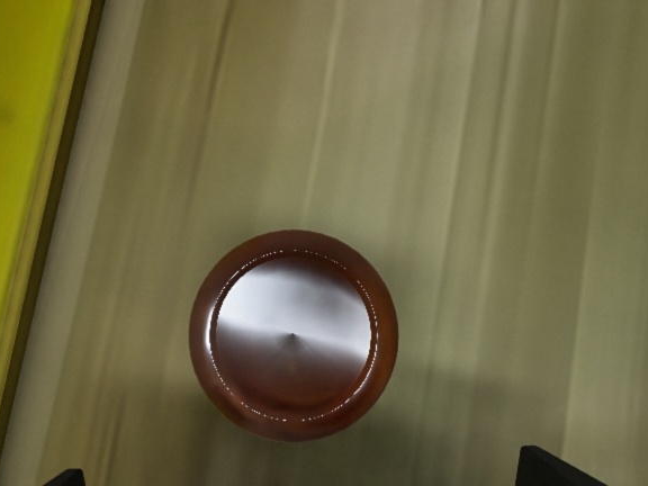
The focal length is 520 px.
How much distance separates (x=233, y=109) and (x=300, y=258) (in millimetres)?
100

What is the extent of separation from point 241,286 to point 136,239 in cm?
8.6

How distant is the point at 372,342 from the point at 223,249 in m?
0.091

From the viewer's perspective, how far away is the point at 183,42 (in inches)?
8.89

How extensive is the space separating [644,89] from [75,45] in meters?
0.242

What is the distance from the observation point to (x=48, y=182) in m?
0.201

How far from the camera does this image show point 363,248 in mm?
219

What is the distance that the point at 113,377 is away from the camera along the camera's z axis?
0.207 metres

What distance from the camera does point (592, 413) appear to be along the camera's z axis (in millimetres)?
216

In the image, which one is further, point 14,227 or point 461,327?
point 461,327

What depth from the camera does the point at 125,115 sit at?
0.221m

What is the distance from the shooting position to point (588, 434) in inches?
8.45

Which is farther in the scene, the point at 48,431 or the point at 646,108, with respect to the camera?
the point at 646,108

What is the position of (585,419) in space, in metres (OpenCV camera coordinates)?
(0.105, 0.071, 0.215)

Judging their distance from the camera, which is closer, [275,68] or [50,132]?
[50,132]

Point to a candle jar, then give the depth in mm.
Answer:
(281, 331), 150 mm

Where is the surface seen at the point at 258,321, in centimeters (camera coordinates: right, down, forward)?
(-1.9, 2.3, 15.0)

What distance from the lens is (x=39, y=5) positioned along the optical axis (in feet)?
0.649
